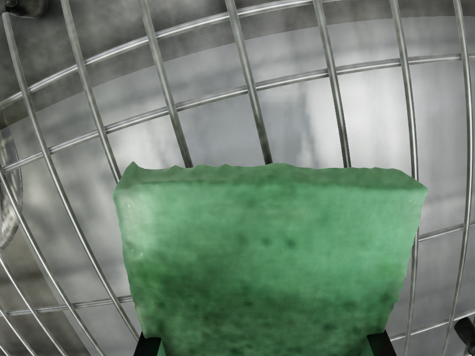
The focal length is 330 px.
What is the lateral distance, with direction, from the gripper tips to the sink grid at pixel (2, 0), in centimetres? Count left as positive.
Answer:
9.6
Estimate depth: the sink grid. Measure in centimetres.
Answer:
8.0
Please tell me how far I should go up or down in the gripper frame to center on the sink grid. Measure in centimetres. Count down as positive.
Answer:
-12.2
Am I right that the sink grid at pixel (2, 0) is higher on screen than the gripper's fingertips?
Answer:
yes
